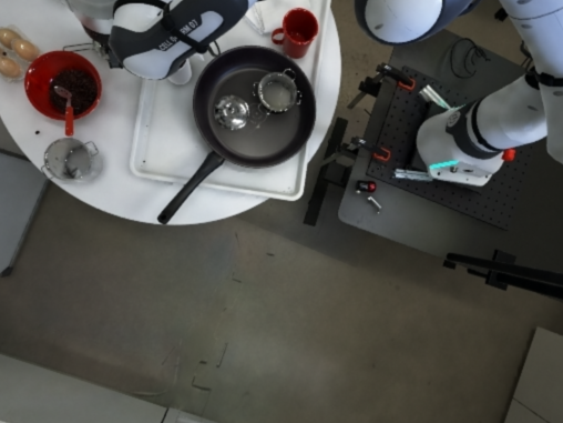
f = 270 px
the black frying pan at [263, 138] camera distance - 74.3 cm
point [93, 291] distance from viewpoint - 138.0 cm
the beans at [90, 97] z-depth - 68.1 cm
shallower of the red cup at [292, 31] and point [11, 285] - The red cup at [292, 31]
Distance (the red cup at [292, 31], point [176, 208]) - 57.2 cm
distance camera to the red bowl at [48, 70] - 66.2 cm
